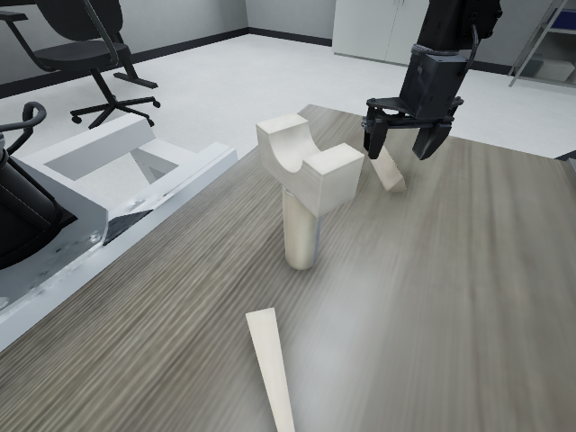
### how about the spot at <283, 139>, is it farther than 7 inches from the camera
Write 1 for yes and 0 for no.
0

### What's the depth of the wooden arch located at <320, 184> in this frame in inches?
About 4.2 inches

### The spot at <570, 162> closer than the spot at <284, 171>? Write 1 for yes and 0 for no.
0

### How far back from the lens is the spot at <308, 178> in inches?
About 4.4 inches

